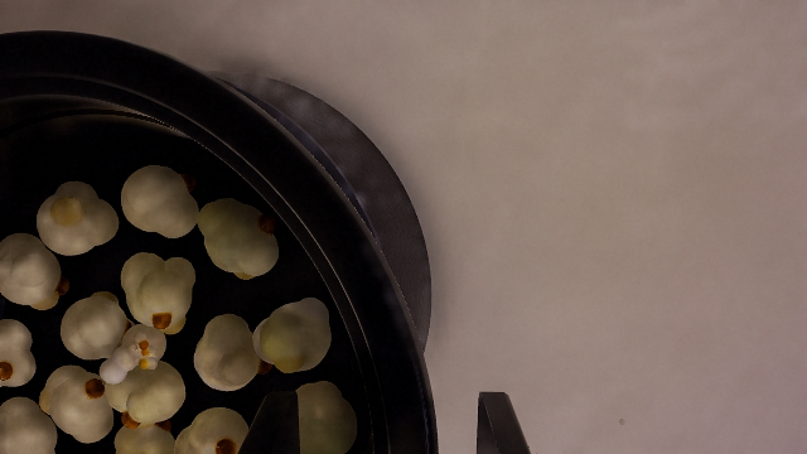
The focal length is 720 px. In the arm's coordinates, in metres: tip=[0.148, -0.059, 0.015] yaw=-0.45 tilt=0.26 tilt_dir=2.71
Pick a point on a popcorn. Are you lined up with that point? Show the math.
Popcorn: at (68, 390)
Going straight down, the gripper lands at: (458, 316)
Gap right in the image ≈ -0.103 m
Gap up in the image ≈ -0.011 m
Image right, in the arm's axes = (cos(yaw), sin(yaw)) = (cos(-0.45), sin(-0.45)) = (0.900, -0.435)
Image up, in the arm's axes = (-sin(yaw), cos(yaw)) = (0.435, 0.900)
Move = gap right × image right + gap up × image up = -0.103 × (0.900, -0.435) + (-0.011) × (0.435, 0.900) = (-0.097, 0.035) m
Target = tip + move = (0.148, -0.059) + (-0.097, 0.035) = (0.051, -0.024) m
Length of the move = √((-0.097)² + 0.035²) = 0.103 m
Lined up (within 0.02 m)? 0.103 ≥ 0.02, so no
